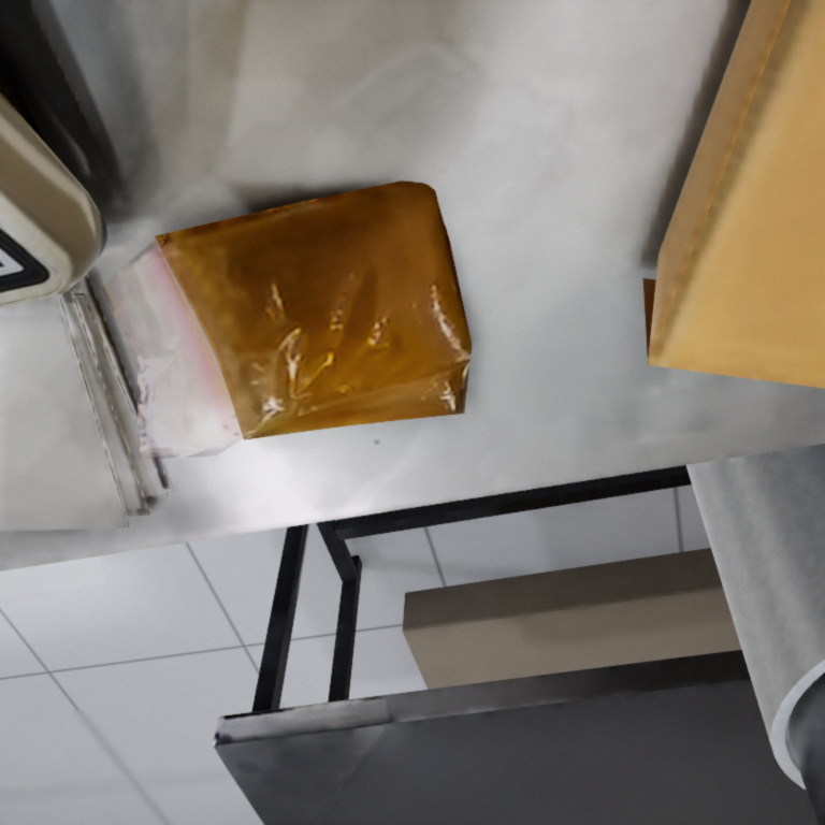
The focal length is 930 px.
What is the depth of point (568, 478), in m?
0.333
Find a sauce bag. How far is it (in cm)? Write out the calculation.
Pixel: (347, 320)
Endpoints: (137, 359), (460, 291)
Apparent size = √((460 - 137)² + (359 - 291)²) = 330 px
Physical size ≈ 9.7 cm
Depth = focal length × physical size / apparent size = 930 × 9.7 / 330 = 27.3 cm
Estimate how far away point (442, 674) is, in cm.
167.1
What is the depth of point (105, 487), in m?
0.333
